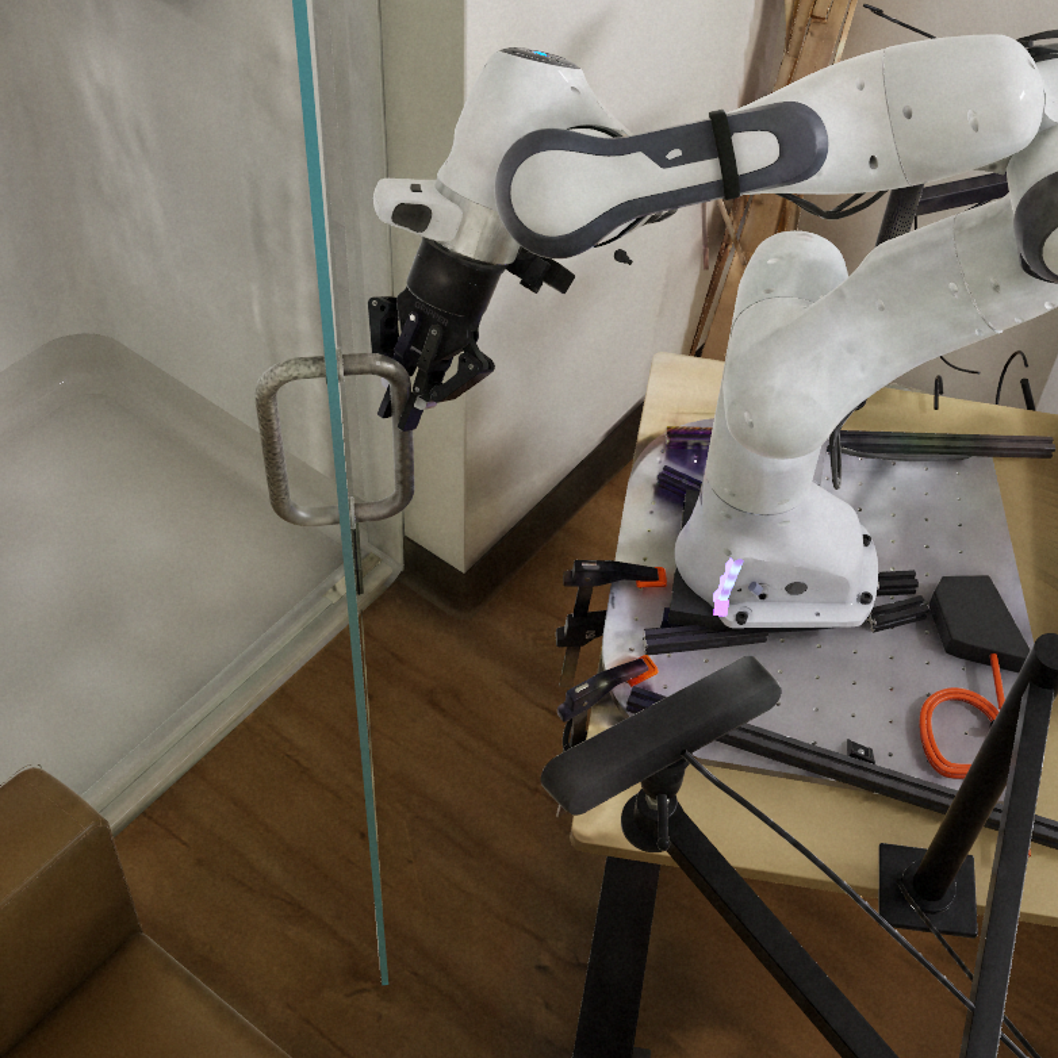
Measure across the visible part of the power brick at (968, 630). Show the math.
Physical span ≈ 8.3 cm
Edge pixels: (943, 645), (1007, 609)
Span in pixels = √((1007 - 943)² + (645 - 609)²) = 73 px
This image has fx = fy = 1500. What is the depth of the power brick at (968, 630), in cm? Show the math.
Depth = focal length · physical span / span in pixels = 1500 · 8.3 / 73 = 170.5 cm
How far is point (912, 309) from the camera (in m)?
1.297
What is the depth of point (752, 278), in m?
1.415
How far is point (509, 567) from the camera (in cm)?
259.3
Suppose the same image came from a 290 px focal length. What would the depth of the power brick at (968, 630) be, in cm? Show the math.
Depth = focal length · physical span / span in pixels = 290 · 8.3 / 73 = 33.0 cm
